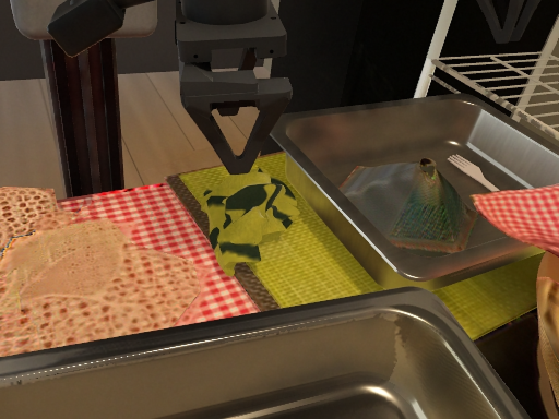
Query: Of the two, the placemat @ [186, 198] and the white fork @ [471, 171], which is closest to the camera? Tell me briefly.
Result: I'd say the placemat.
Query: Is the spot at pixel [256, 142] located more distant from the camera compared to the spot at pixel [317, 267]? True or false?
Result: false
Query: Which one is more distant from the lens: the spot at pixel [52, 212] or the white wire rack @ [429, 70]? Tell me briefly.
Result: That's the white wire rack @ [429, 70].
